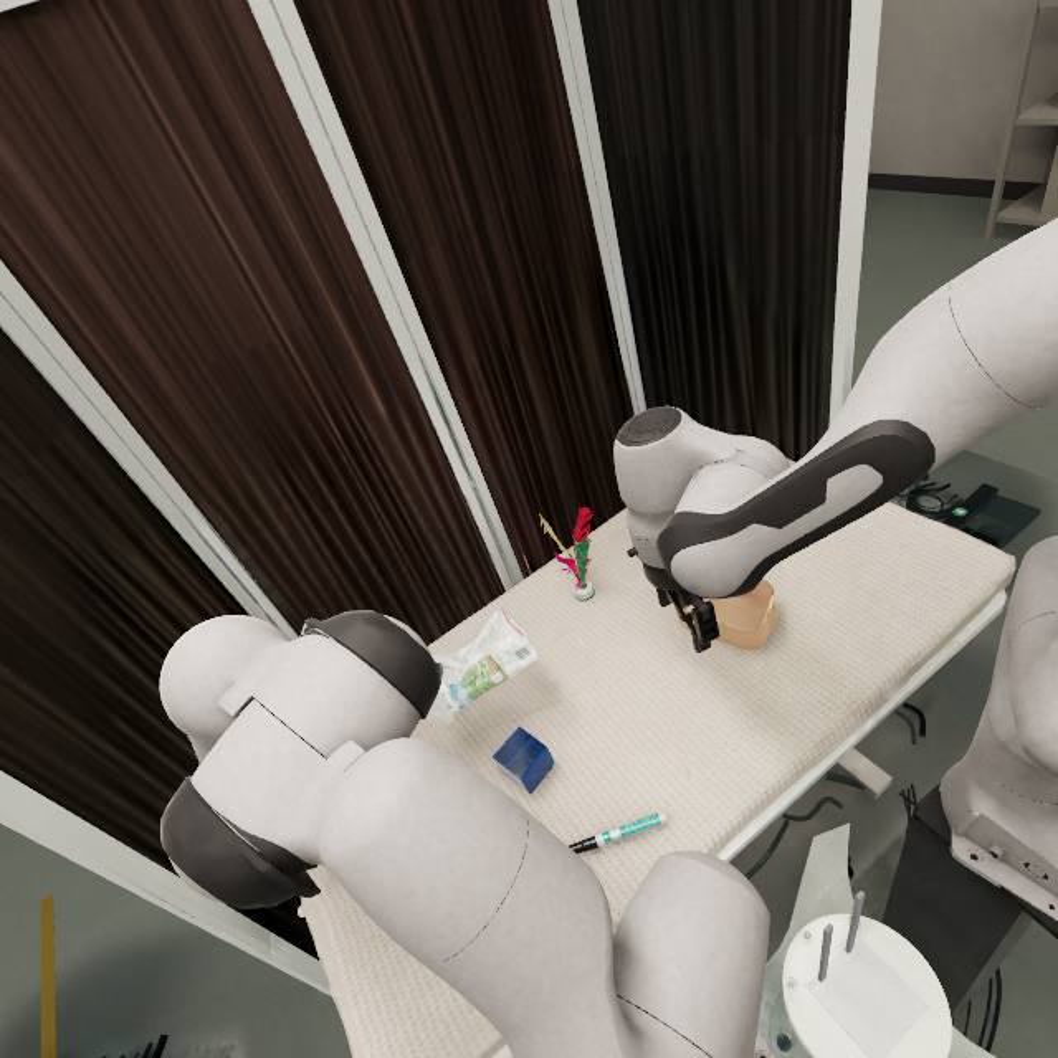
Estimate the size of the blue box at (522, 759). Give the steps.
True size ≈ 8.1 cm
Opposite edges: (502, 744), (545, 775)
Size in the image = √((545 - 502)² + (775 - 744)²) = 53 px
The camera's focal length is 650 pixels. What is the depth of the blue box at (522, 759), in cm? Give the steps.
Depth = focal length × true size / size in the image = 650 × 8.1 / 53 = 99.3 cm
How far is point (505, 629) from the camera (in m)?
1.033
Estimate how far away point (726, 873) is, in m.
0.496
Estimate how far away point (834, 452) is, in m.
0.485
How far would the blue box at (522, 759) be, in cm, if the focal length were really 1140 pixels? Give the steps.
Depth = focal length × true size / size in the image = 1140 × 8.1 / 53 = 174.2 cm
